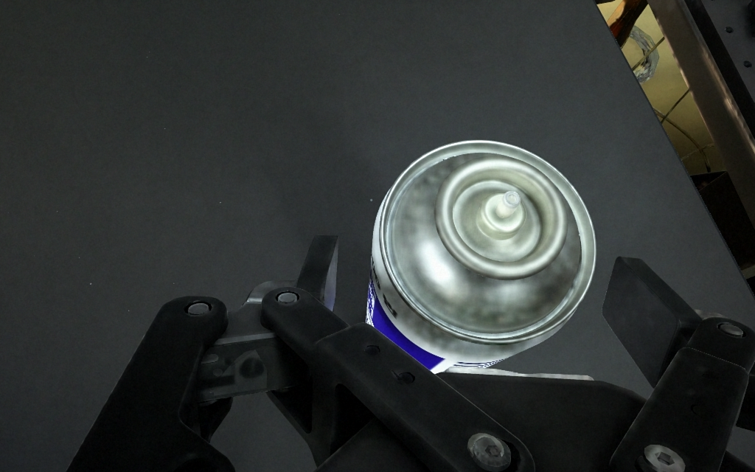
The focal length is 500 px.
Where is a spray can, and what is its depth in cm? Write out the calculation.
Pixel: (512, 221)
Edge pixels: (388, 191), (565, 323)
Size in pixels = √((565 - 388)² + (323 - 191)²) = 221 px
Physical size ≈ 5.6 cm
Distance from the camera = focal length · physical size / size in pixels = 500 · 5.6 / 221 = 12.7 cm
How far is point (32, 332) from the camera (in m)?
0.281
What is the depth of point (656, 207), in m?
0.324
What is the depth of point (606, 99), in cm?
35.2
